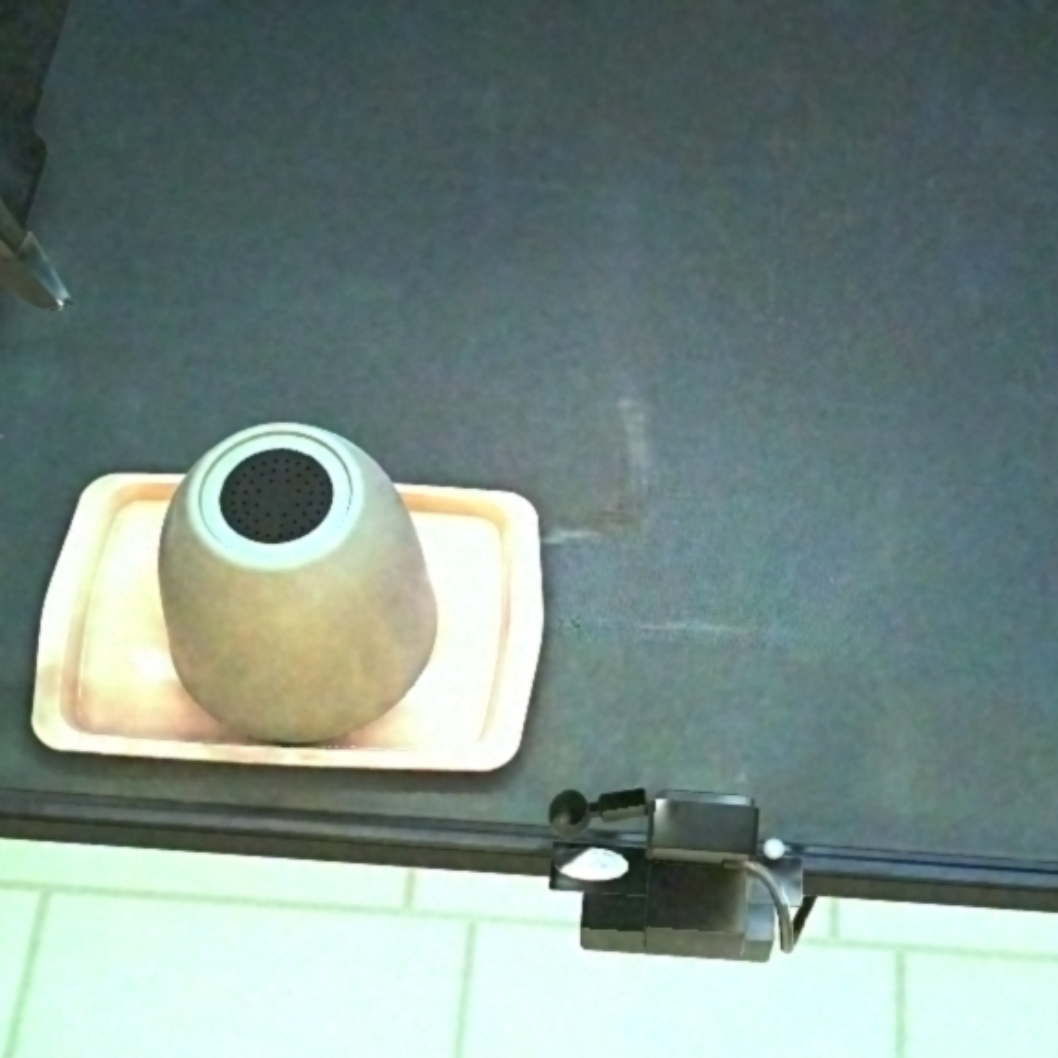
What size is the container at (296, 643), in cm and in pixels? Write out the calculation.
Real size ≈ 14.6 cm
Edges: (247, 428), (334, 736)
Apparent size = √((334 - 247)² + (736 - 428)²) = 320 px
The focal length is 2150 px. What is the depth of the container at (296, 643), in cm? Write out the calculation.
Distance from the camera = focal length · real size / apparent size = 2150 · 14.6 / 320 = 98.1 cm
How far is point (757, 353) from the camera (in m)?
1.099
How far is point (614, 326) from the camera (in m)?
1.105
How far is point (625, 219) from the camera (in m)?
1.144
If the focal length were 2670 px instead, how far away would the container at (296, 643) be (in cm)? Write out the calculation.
Distance from the camera = focal length · real size / apparent size = 2670 · 14.6 / 320 = 121.8 cm
